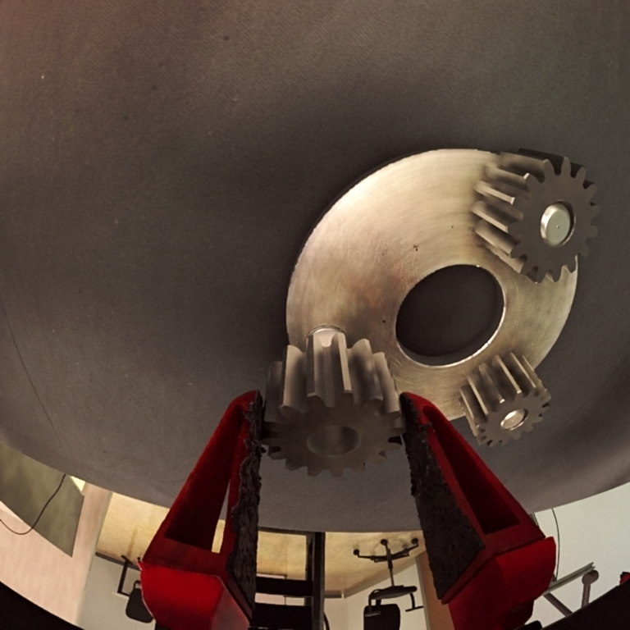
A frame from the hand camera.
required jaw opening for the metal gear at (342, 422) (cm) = 3.8
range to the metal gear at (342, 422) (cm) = 8.1
